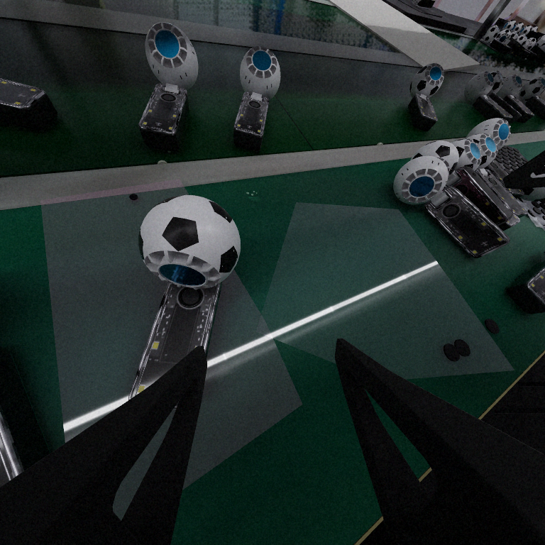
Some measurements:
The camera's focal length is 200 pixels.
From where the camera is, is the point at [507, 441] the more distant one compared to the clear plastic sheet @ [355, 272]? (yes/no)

No

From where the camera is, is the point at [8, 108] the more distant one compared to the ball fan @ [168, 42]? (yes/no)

No

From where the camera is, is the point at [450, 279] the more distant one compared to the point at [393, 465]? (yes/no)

Yes

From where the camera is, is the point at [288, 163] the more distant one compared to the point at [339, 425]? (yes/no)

Yes

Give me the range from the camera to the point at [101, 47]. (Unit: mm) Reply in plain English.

From the lens, the point at [101, 47] is about 338 millimetres away.

